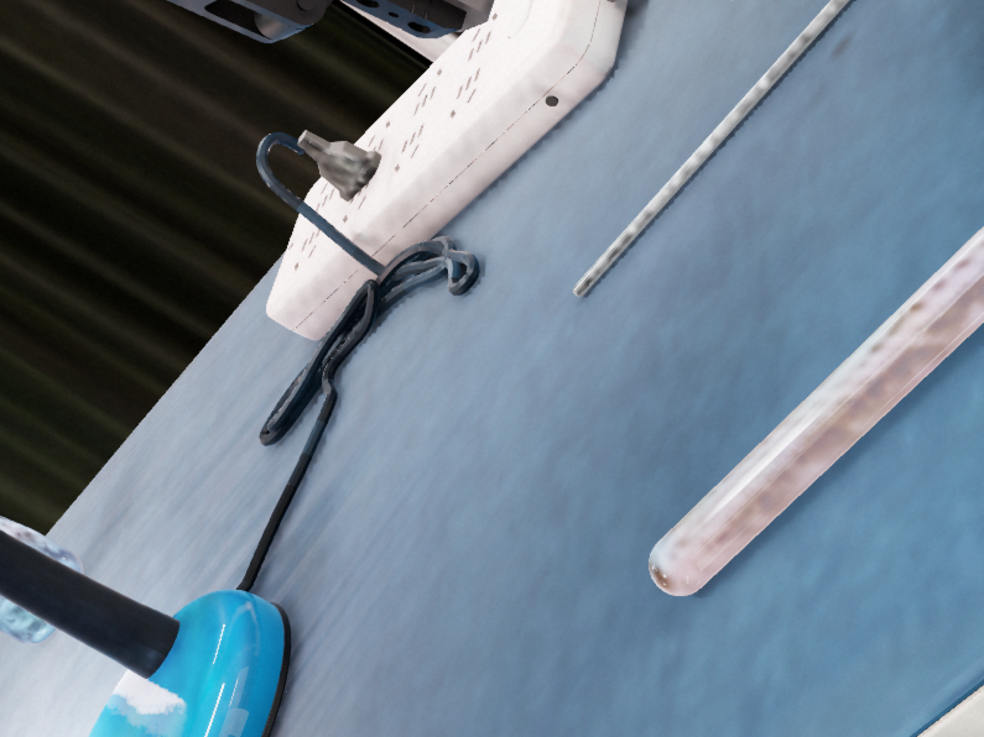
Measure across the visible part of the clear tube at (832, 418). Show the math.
Actual size ~ 1.5 cm
Edges: (809, 394), (856, 442)
Size in pixels = sqrt((856 - 809)**2 + (442 - 394)**2) = 67 px
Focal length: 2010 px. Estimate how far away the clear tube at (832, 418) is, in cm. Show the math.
Depth = focal length * actual size / size in pixels = 2010 * 1.5 / 67 = 45.0 cm
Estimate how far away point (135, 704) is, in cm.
75.8
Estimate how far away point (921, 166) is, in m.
0.524
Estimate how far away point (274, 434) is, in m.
0.883
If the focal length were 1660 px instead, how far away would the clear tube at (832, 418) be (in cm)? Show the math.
Depth = focal length * actual size / size in pixels = 1660 * 1.5 / 67 = 37.2 cm
